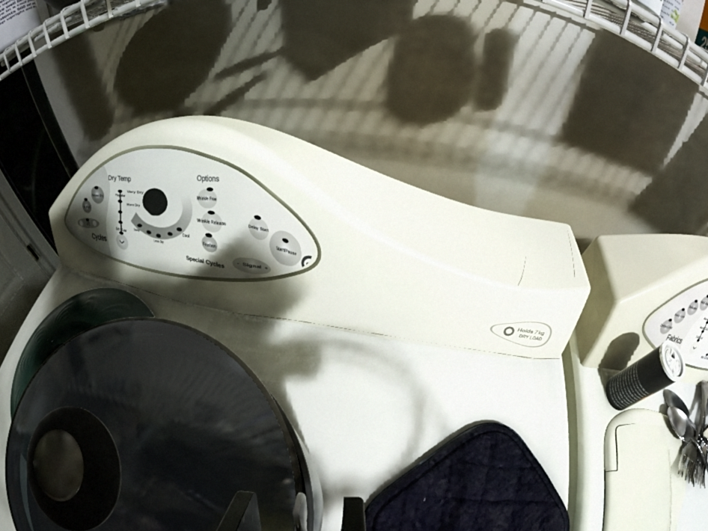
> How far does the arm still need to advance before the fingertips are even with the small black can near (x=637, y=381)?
The small black can near (x=637, y=381) is 12.4 centimeters ahead.
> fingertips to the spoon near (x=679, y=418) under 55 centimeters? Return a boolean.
true
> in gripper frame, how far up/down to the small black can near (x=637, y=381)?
The gripper's vertical error to the small black can near (x=637, y=381), expressed in its own frame, is 1.1 centimeters down.
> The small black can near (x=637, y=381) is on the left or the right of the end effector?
Going by the photo, right.
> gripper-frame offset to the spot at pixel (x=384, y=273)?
5.0 centimeters to the right, 9.2 centimeters up and 18.3 centimeters forward in the hand's frame.
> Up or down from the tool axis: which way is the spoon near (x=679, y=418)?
In the gripper's frame, pointing straight at the spoon near (x=679, y=418) requires the gripper to move down.
